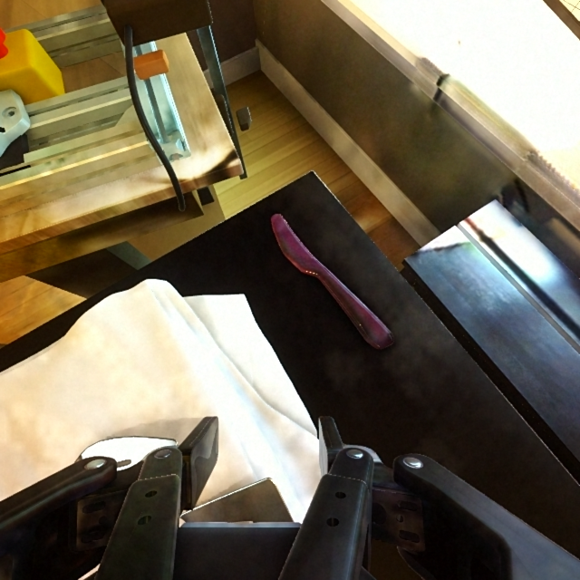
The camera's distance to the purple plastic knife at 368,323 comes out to 259 millimeters.
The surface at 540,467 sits 229 millimeters from the camera.
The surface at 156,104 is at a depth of 337 millimeters.
